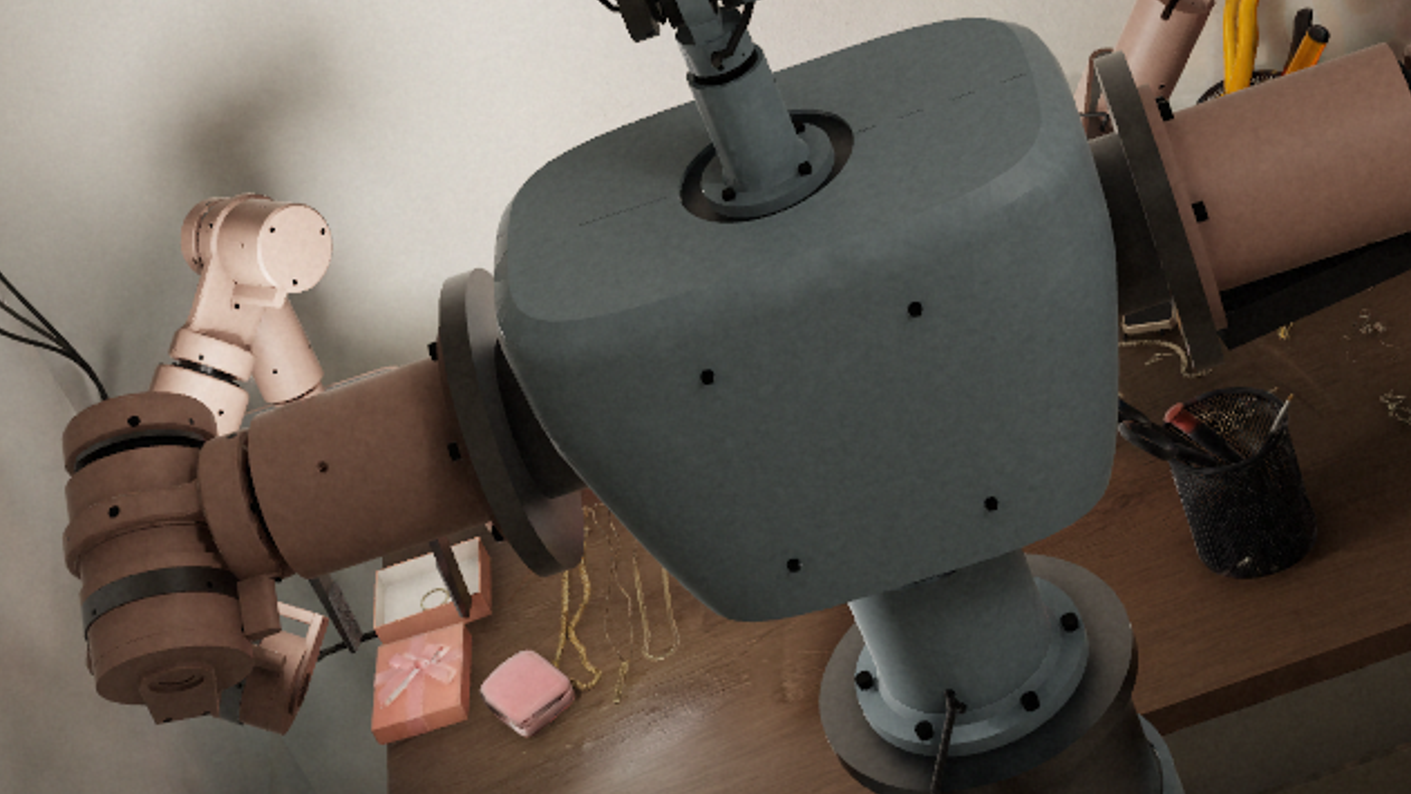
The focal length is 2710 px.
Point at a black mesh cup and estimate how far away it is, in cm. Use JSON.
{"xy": [1269, 522], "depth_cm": 176.1}
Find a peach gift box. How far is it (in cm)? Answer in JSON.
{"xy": [412, 685], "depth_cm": 199.2}
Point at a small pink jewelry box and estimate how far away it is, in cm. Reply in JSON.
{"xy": [522, 692], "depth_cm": 193.1}
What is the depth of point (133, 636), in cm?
140.3
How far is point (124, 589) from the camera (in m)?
1.412
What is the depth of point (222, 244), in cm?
181.6
